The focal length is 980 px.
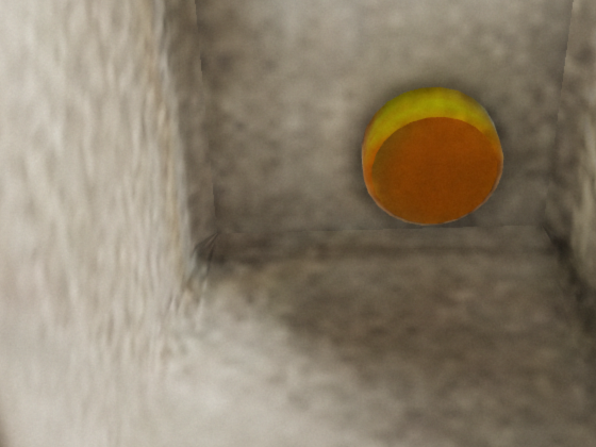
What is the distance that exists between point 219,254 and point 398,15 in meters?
0.04

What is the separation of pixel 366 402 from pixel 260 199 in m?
0.03

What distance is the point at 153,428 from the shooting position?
0.12 m

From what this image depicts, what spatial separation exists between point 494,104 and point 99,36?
54 millimetres

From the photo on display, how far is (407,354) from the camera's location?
12.5cm

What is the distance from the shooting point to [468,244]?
5.40 inches

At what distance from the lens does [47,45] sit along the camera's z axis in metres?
0.08

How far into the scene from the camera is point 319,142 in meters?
0.13

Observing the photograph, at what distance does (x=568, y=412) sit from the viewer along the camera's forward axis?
11.8cm

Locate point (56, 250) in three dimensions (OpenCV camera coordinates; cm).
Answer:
(-2.1, 0.2, 8.8)

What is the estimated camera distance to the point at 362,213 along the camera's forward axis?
0.14 m

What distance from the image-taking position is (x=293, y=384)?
0.400 feet

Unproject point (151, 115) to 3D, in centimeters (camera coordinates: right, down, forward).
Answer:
(-1.7, -1.2, 11.3)
